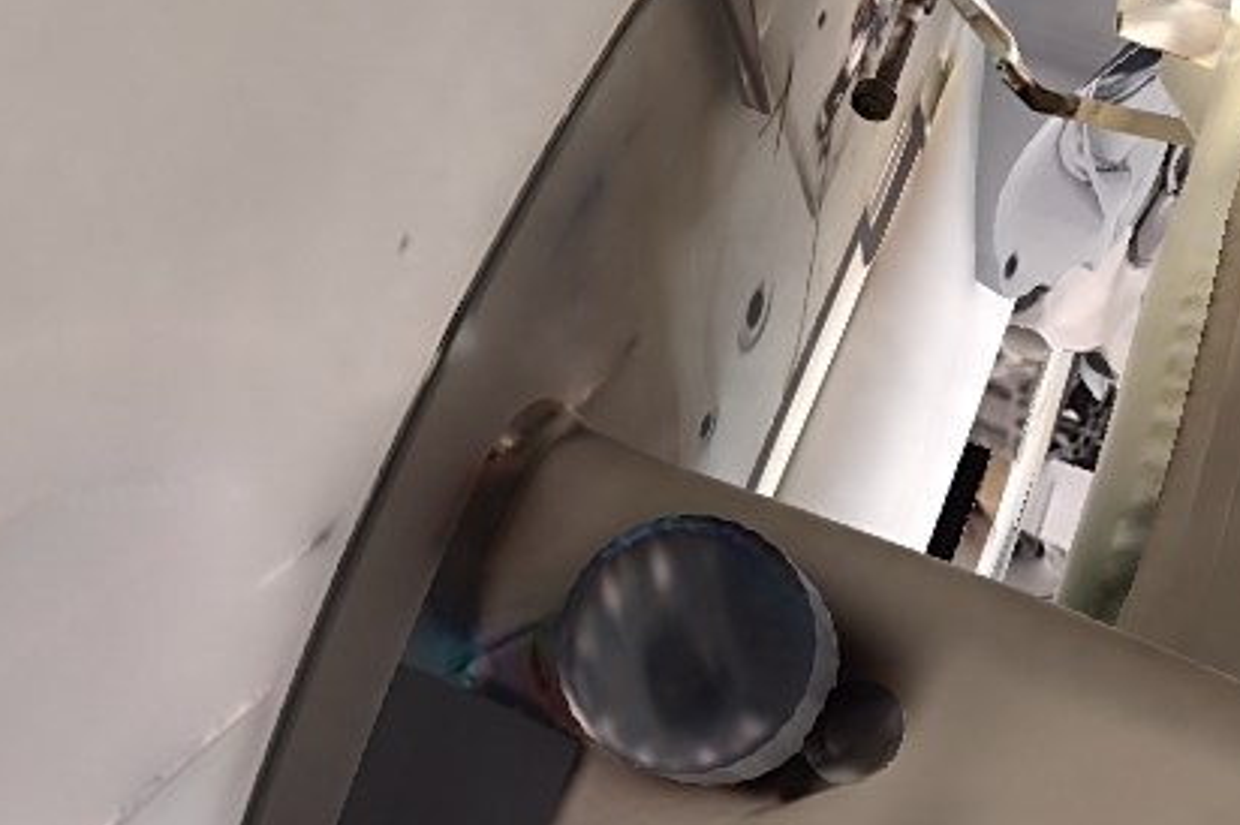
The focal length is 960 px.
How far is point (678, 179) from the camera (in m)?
0.195
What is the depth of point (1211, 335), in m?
0.192
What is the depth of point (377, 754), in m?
0.161
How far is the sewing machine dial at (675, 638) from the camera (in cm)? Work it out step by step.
Real size ≈ 4.1 cm
Opposite edges: (575, 584), (817, 716)
Size in pixels = √((817 - 575)² + (716 - 584)²) = 276 px
Depth = focal length · real size / size in pixels = 960 · 4.1 / 276 = 14.3 cm
